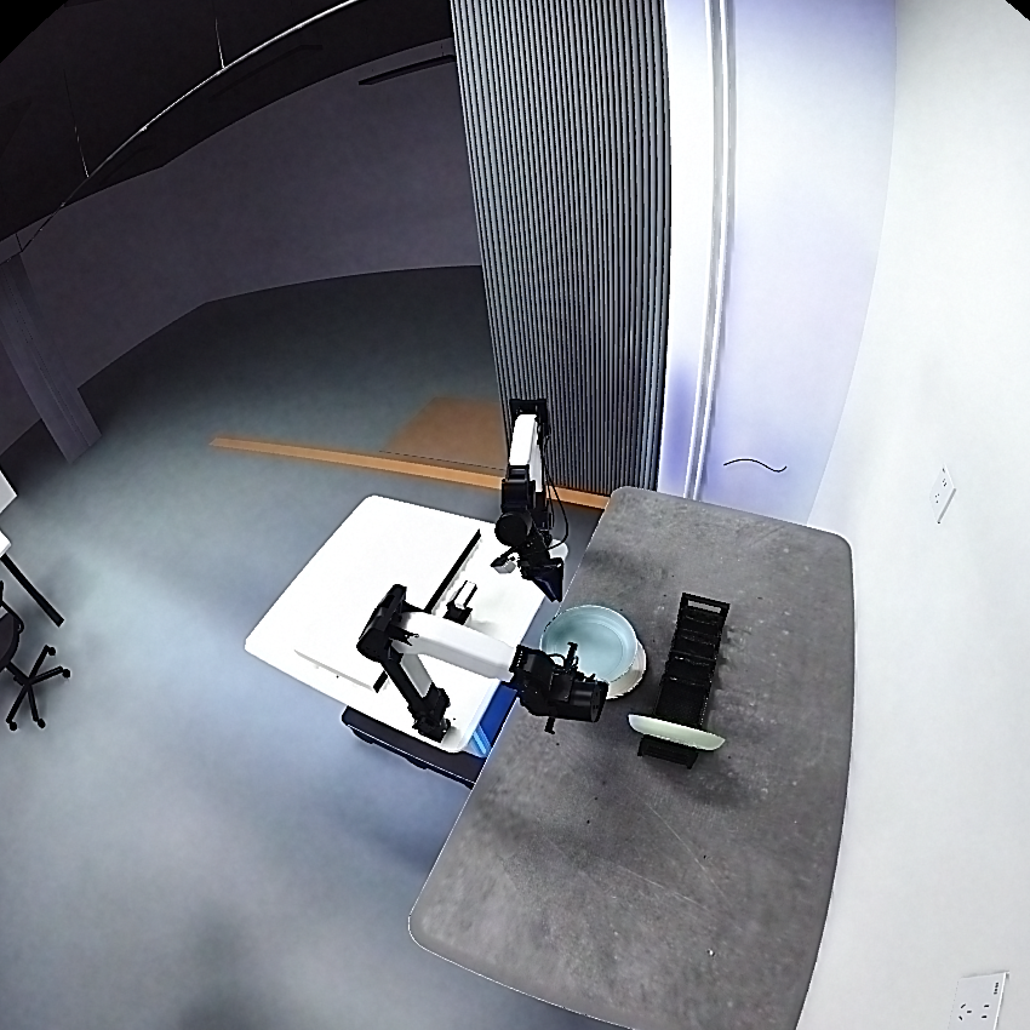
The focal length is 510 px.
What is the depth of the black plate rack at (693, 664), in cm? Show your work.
Physical size ≈ 10.9 cm
Edge pixels: (667, 655), (714, 667)
Apparent size = sqrt((714 - 667)^2 + (667 - 655)^2) = 49 px
Depth = focal length * physical size / apparent size = 510 * 10.9 / 49 = 113.4 cm
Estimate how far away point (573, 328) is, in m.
2.042
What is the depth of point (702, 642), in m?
1.140
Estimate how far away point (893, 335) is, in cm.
109.2
